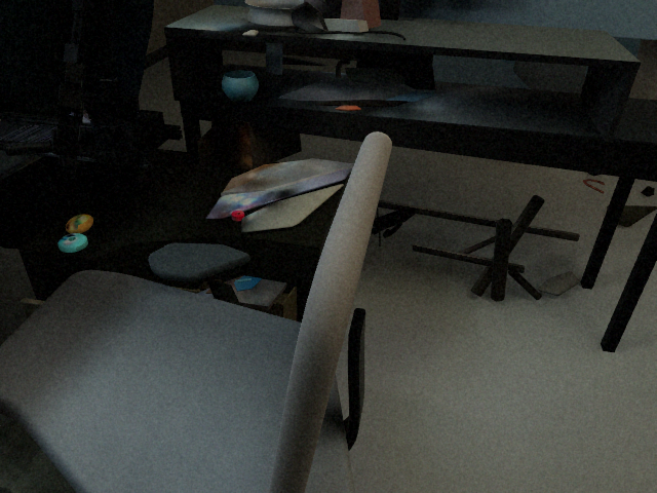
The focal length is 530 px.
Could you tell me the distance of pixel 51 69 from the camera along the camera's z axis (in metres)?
1.360

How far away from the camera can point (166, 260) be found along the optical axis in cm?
119.8

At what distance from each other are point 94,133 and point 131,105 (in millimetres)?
107

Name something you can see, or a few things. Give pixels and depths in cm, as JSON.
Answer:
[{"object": "orange-brown disc", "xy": [82, 224], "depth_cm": 135.5}, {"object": "teal bowl", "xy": [235, 80], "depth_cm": 154.4}]

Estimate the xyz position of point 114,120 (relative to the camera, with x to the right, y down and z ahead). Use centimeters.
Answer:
(-48.6, -28.5, 119.8)

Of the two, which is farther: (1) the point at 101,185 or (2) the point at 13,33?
(1) the point at 101,185

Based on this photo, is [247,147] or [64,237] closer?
[64,237]

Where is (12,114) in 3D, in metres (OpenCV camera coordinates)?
(-0.843, -0.352, 1.409)

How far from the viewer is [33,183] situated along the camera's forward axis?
1.617 meters

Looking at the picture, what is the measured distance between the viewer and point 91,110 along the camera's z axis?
1.194 m

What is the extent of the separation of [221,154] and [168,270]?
0.635 metres

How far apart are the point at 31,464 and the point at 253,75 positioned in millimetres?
1173

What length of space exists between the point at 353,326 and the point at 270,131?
41.62 inches

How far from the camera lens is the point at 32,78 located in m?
1.401

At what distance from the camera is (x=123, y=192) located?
153.5cm

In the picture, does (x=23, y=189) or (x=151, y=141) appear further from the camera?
(x=23, y=189)

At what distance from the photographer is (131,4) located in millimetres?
1305

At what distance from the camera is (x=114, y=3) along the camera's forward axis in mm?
1287
